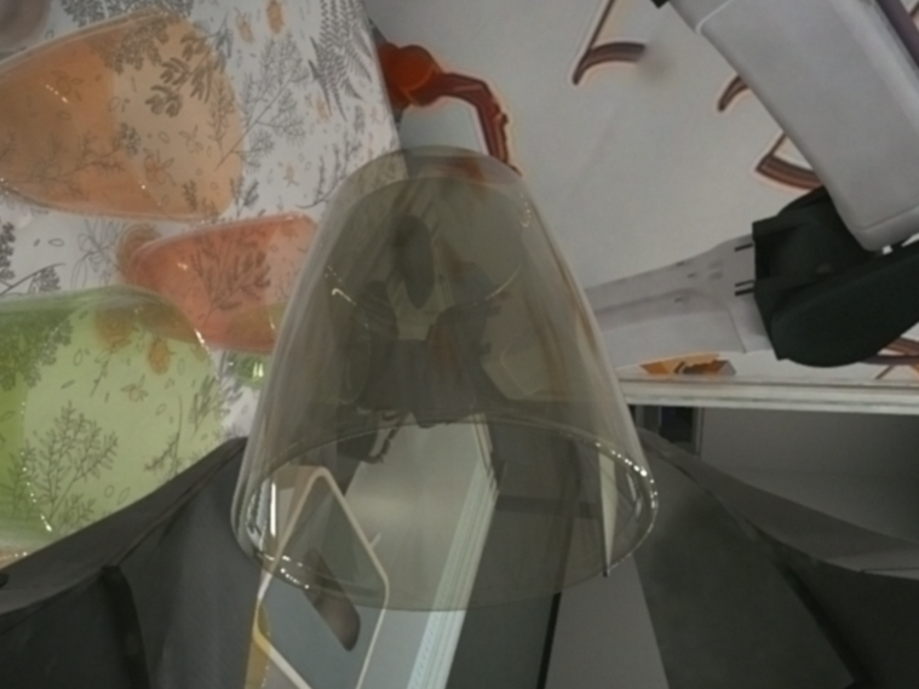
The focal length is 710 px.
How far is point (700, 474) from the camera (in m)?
0.11
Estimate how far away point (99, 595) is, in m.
0.08
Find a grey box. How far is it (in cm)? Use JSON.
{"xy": [283, 682], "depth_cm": 46.6}
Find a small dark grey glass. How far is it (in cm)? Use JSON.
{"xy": [415, 377], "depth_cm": 10.2}
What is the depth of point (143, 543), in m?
0.09
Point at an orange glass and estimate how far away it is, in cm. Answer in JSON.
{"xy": [61, 105], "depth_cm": 27.1}
